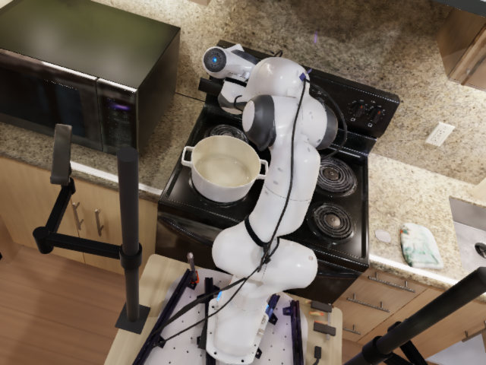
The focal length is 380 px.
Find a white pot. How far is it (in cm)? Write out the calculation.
Location: (222, 178)
Opposite edges: (202, 139), (246, 193)
Apparent span = √((246 - 202)² + (193 - 139)²) = 70 px
Physical span ≈ 25.3 cm
Distance from the camera = focal length · physical span / apparent span = 380 · 25.3 / 70 = 137.3 cm
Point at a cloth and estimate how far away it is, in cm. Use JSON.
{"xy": [418, 255], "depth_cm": 141.3}
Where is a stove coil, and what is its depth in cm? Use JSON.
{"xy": [329, 172], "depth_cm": 154.6}
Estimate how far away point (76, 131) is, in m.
1.380
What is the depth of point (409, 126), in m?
1.642
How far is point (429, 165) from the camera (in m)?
1.769
